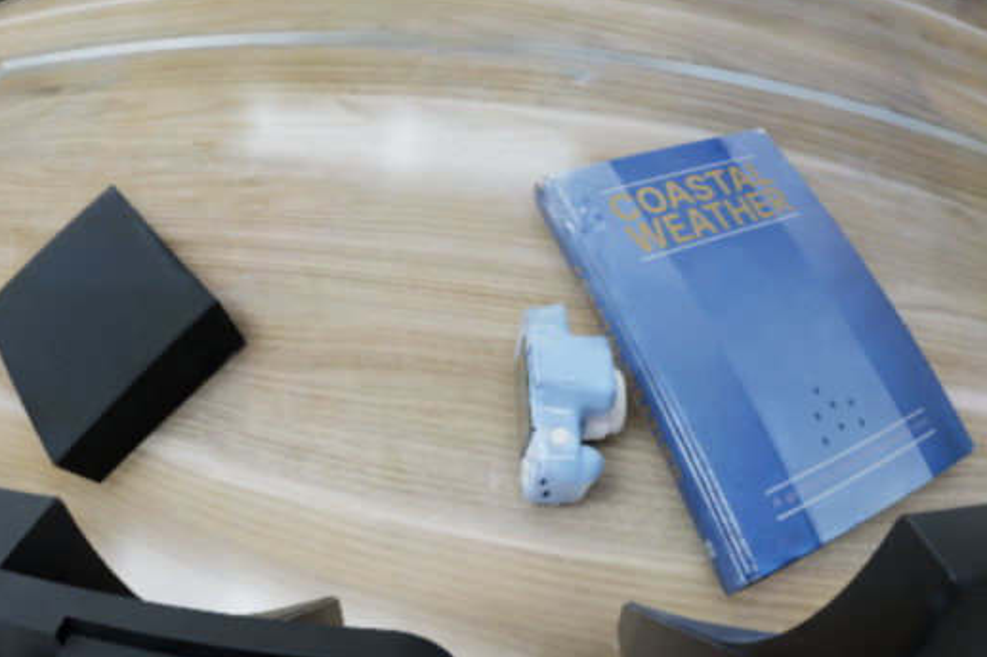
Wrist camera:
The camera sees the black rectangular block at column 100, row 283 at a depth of 12.8 inches.
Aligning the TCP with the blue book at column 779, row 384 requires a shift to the right.
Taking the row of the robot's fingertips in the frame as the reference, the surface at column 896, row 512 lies above it.
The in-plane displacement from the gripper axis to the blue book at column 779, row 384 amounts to 5.7 inches to the right and 0.5 inches down.
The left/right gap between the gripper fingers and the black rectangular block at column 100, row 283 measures 9.0 inches to the left.
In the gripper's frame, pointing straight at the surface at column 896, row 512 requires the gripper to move down.
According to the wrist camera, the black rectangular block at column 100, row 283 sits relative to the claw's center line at 0.8 inches up.
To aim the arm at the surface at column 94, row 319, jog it 8.7 inches to the left and 0.3 inches up.
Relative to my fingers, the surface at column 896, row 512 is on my right.
